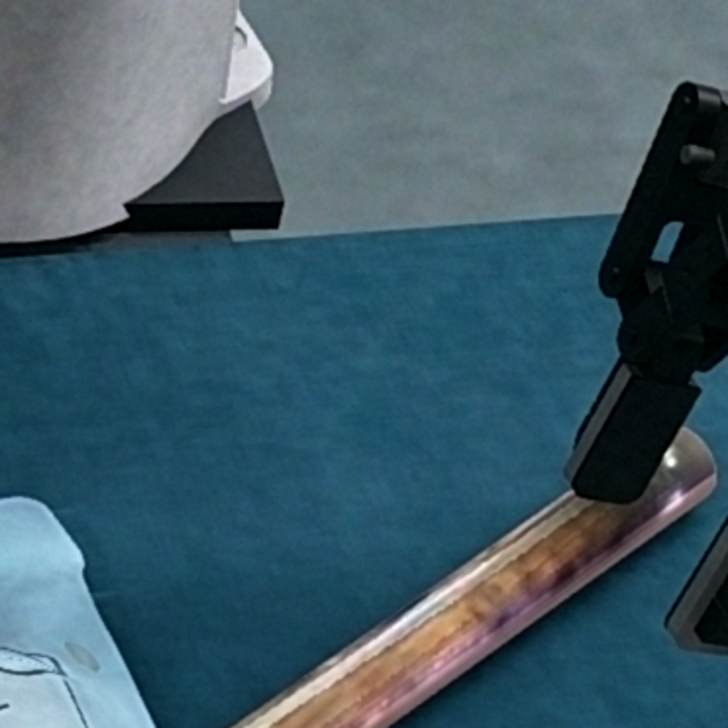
the surface at <621, 656> camera depth: 1.43 m
lens-to-surface at <460, 454> distance: 1.48 m
camera depth of the brown wooden rod at <570, 526>: 1.43 m
the surface at <205, 591> depth estimate: 1.42 m
